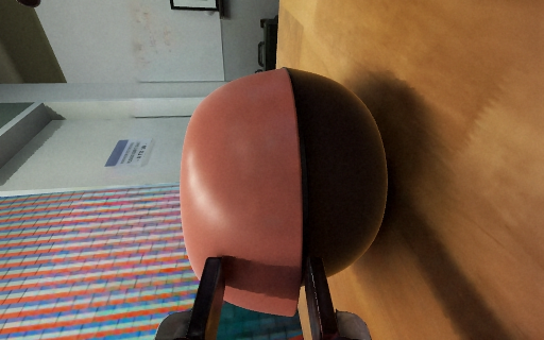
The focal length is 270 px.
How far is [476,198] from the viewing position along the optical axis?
0.115 meters

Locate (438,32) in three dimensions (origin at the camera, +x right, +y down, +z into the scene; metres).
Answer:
(0.082, -0.068, 0.132)

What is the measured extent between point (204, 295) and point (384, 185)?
4.63 inches

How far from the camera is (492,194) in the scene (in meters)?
0.108

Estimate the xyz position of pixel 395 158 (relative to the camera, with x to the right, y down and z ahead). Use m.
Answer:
(0.080, -0.007, 0.173)

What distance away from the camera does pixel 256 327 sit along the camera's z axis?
702 millimetres

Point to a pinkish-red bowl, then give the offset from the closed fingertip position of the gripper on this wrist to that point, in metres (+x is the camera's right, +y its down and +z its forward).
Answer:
(254,193), offset (-0.004, -0.038, -0.014)

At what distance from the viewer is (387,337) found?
7.65 inches

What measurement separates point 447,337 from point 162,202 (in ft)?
3.469

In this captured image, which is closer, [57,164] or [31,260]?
[31,260]

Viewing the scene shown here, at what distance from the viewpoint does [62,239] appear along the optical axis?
91.9 cm

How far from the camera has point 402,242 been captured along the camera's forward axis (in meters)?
0.170

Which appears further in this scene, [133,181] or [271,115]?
[133,181]

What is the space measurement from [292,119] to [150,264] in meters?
0.883

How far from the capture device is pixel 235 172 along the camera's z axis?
0.401ft

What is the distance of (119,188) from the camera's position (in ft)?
3.689

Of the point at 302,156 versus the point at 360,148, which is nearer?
the point at 360,148

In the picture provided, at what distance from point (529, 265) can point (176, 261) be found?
89.2 centimetres
